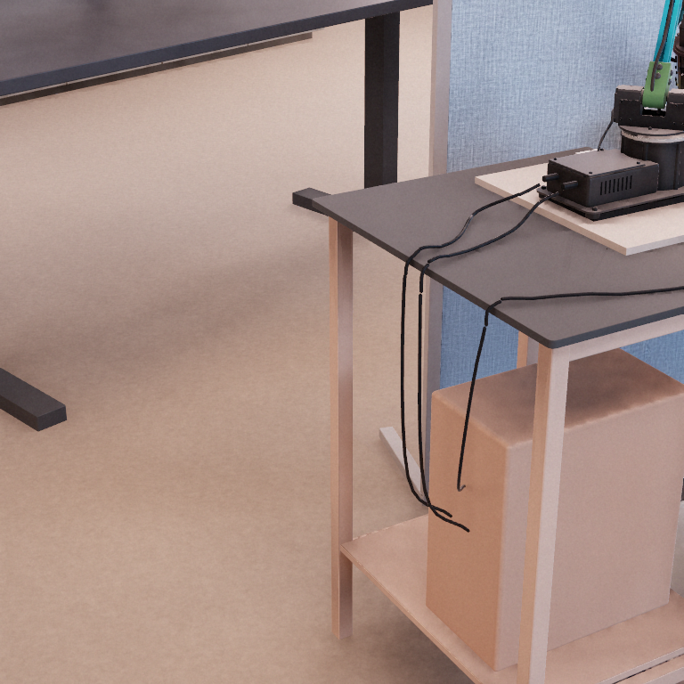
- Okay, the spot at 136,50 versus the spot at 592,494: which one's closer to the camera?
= spot at 592,494
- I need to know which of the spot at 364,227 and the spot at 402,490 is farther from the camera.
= spot at 402,490
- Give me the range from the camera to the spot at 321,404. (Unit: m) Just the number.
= 2.8
